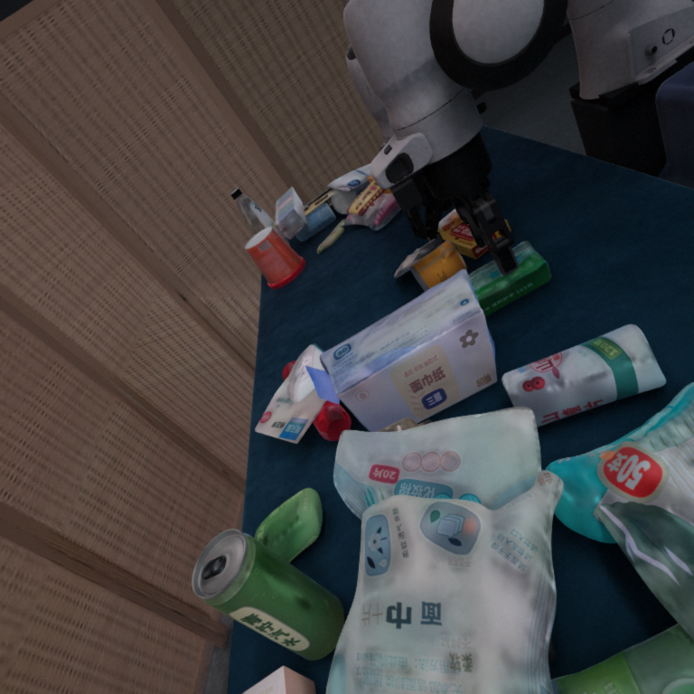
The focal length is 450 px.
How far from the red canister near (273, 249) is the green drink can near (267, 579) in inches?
33.6
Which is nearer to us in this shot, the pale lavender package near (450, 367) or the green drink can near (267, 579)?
green drink can
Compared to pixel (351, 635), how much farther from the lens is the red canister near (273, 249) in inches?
30.5
